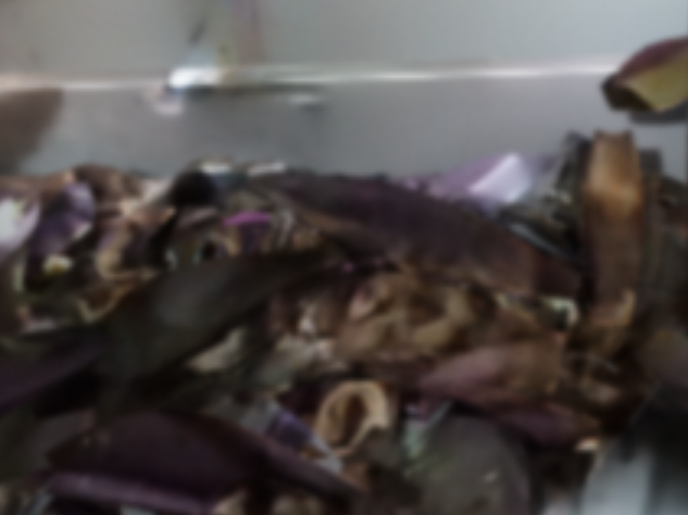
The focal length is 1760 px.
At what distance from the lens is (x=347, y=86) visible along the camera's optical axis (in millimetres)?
452

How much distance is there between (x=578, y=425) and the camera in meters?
0.362

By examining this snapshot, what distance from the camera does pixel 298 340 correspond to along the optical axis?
1.293ft

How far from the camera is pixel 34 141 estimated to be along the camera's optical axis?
0.476 m

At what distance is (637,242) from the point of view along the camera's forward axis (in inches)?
15.77

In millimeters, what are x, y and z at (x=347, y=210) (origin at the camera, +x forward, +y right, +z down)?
(403, 1, -11)

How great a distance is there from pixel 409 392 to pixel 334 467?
33mm

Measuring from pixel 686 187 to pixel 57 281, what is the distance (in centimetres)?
16.2

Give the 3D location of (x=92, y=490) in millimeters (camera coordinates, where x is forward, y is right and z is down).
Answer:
(348, -50, 47)

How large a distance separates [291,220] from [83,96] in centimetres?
7.5

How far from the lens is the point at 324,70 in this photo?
1.488 ft

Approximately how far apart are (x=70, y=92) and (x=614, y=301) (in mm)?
156

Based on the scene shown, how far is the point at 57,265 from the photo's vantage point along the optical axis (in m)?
0.418

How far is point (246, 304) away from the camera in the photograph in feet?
1.268

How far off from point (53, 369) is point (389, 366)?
72mm

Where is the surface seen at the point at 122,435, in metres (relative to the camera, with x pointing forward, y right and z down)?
(0.354, -0.045, 0.036)

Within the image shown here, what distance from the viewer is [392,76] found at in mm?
449
